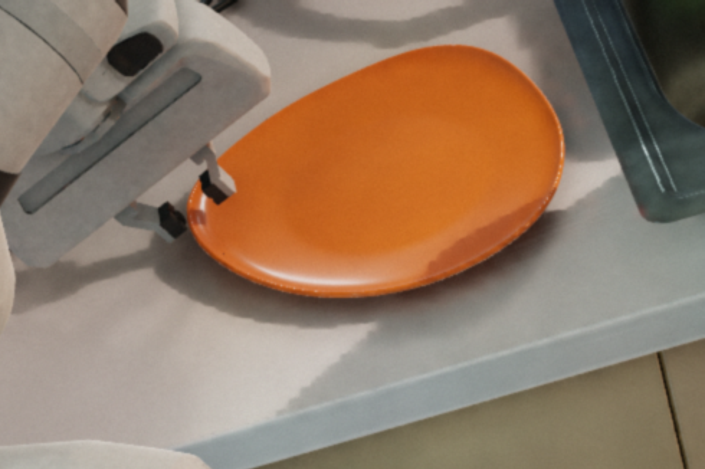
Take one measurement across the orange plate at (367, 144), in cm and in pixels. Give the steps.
Physical size ≈ 23.6 cm
Edge pixels: (221, 264), (548, 101)
Size in pixels = √((548 − 221)² + (264 − 101)²) = 365 px
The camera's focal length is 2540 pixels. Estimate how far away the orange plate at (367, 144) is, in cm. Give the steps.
Depth = focal length × physical size / size in pixels = 2540 × 23.6 / 365 = 164.2 cm
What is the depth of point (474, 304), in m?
1.51
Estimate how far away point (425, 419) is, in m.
1.52
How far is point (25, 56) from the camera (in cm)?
138.3
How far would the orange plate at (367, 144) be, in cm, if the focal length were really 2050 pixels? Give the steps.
Depth = focal length × physical size / size in pixels = 2050 × 23.6 / 365 = 132.5 cm
